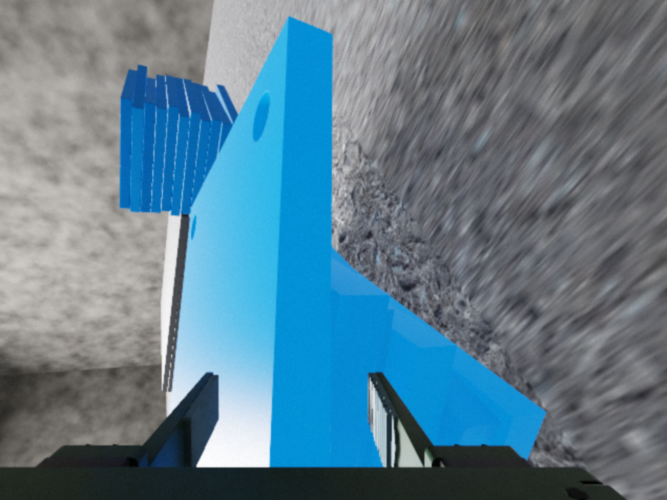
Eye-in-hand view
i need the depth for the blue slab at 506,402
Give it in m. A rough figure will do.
0.31

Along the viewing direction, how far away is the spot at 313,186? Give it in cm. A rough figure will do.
25

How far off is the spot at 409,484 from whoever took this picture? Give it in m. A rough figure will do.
0.09

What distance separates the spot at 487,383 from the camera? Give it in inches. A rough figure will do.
13

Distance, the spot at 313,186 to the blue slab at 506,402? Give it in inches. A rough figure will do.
9

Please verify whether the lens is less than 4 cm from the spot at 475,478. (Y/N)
N

